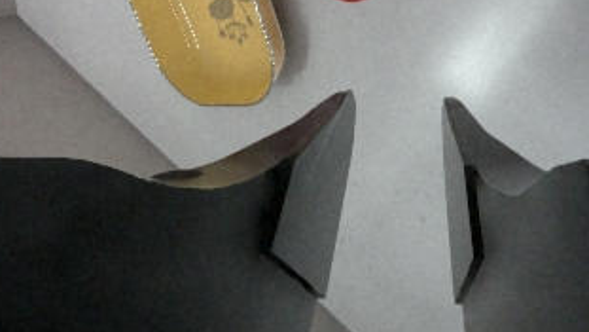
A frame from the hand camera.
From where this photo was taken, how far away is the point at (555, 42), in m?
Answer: 0.19 m.
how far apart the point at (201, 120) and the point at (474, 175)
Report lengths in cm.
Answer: 41 cm.
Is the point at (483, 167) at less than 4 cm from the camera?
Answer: No.
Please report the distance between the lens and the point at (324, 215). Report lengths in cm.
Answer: 11 cm.
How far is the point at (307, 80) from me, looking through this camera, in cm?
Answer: 34 cm.
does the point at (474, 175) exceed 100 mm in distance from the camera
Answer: No.
